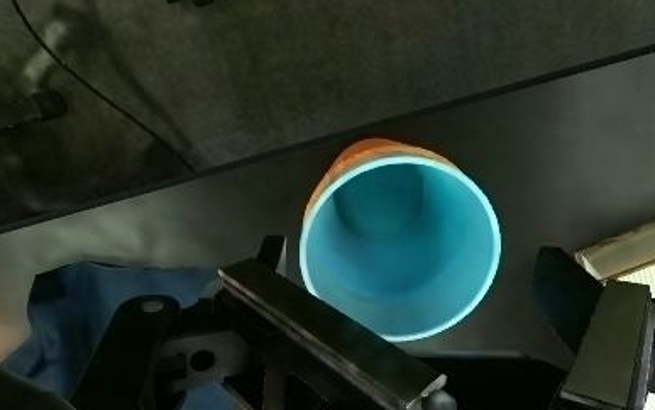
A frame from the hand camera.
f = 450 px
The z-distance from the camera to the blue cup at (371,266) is 23.1 centimeters.
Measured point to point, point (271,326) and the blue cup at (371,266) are 14.0 centimeters apart.
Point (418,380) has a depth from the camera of 7.3 centimeters.
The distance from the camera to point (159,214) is 28.1 centimeters.
